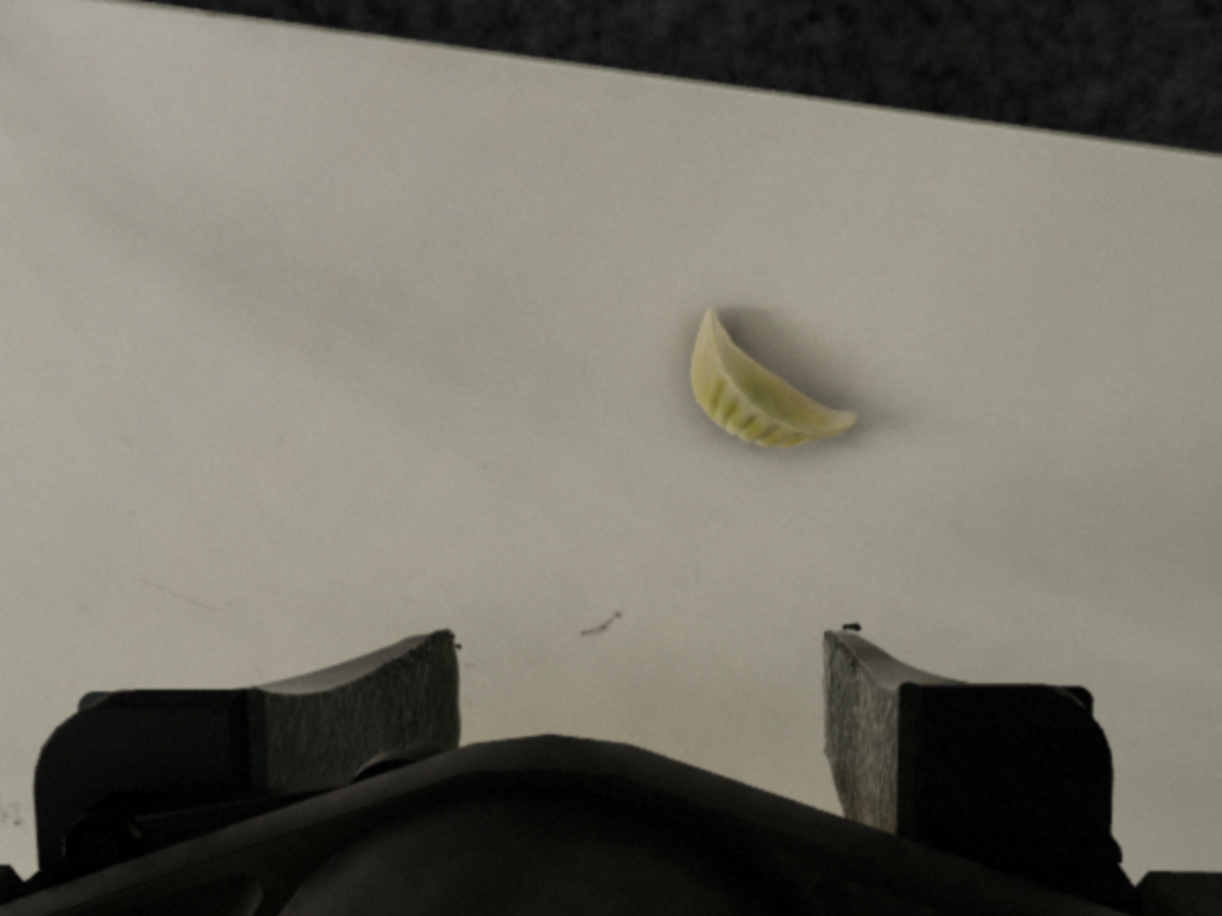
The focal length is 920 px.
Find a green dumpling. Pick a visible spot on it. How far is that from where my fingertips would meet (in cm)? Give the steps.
Where the fingertips would meet: at (641, 692), depth ≈ 17.4 cm
Green dumpling: at (721, 364), depth ≈ 25.4 cm
Ahead = object depth - fingertip depth = 25.4 - 17.4 = 8.0 cm
Right of the fingertips ≈ 1.4 cm
Down from the fingertips ≈ -6.4 cm
Straight-line distance = √(ahead² + right² + down²) = √(8.0² + 1.4² + (-6.4)²) = 10.3 cm
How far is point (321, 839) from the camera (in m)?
0.08
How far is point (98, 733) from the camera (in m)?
0.10
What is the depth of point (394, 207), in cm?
26.7
